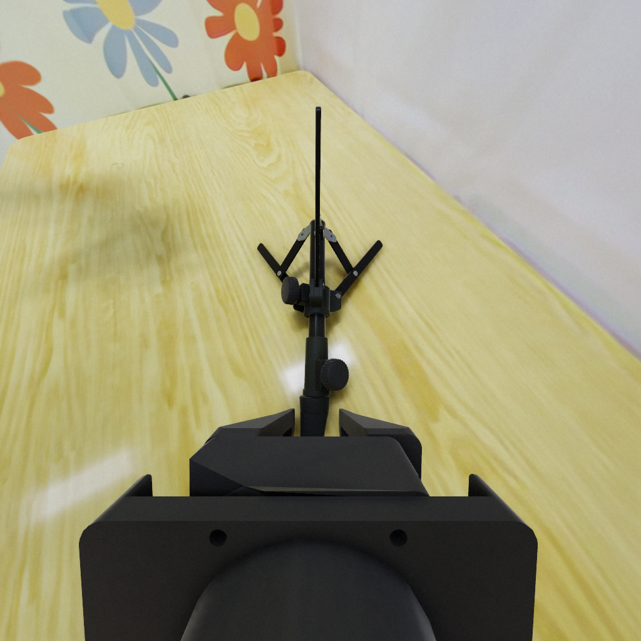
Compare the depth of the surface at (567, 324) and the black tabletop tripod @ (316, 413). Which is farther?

the surface at (567, 324)

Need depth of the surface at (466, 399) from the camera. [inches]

6.5 inches

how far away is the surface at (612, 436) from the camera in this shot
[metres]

0.152 metres

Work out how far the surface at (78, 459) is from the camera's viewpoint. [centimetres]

15.9 centimetres

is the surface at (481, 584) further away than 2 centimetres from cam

yes

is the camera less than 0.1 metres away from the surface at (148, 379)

no

